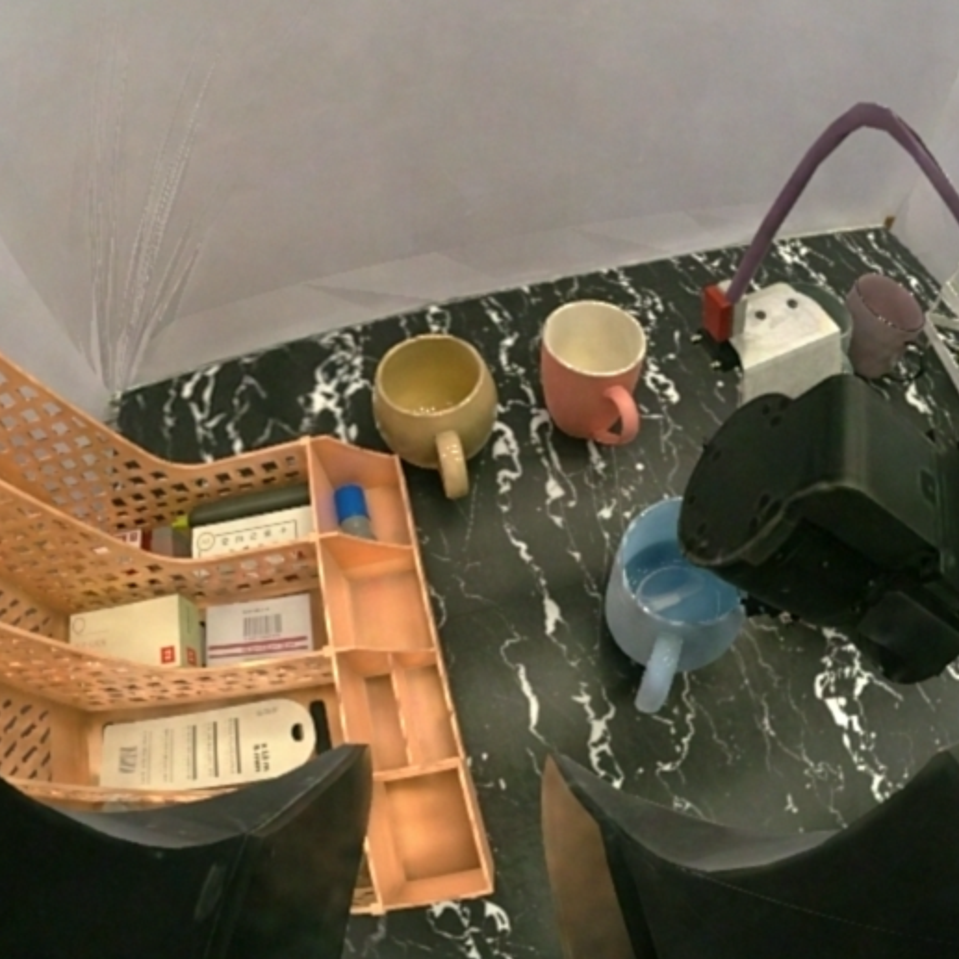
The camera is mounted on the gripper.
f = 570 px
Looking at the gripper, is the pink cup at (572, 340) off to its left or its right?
right
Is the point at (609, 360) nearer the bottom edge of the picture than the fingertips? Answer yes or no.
No.
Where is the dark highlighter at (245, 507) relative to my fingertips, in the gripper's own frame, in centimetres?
left 17.8 / down 11.9 / forward 30.4
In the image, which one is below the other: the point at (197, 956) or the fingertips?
The point at (197, 956).
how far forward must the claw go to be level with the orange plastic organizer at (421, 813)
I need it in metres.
0.135
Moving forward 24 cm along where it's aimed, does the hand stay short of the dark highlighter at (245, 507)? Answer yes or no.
Yes.
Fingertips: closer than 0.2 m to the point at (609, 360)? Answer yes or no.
No.
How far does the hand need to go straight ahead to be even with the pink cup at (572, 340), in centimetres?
41.1
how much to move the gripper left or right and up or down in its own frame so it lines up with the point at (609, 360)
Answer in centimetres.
right 12.8 / down 2.9
